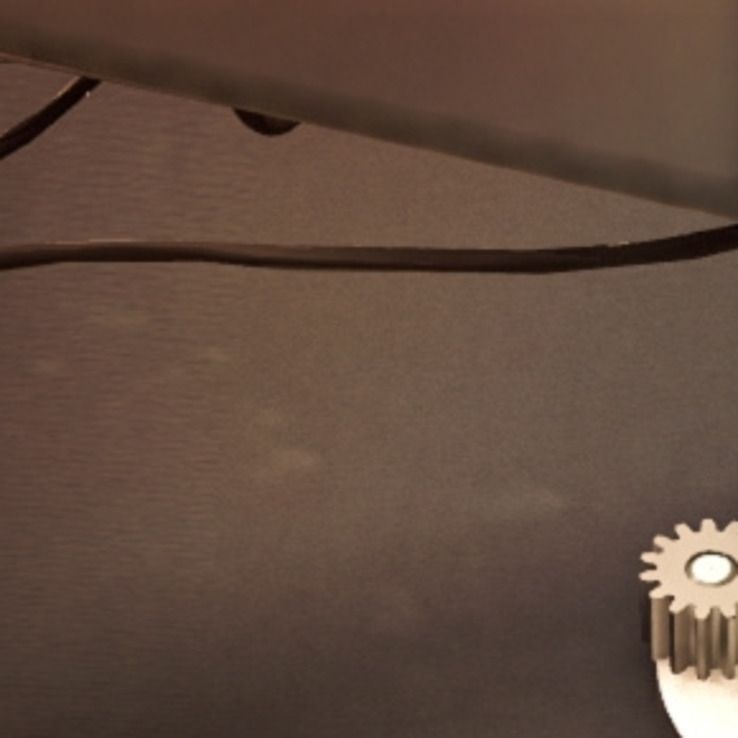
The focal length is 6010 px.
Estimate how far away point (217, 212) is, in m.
1.891
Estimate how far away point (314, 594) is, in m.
1.762
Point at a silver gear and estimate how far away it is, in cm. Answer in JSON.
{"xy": [706, 645], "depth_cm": 171.3}
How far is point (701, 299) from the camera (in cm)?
185.7
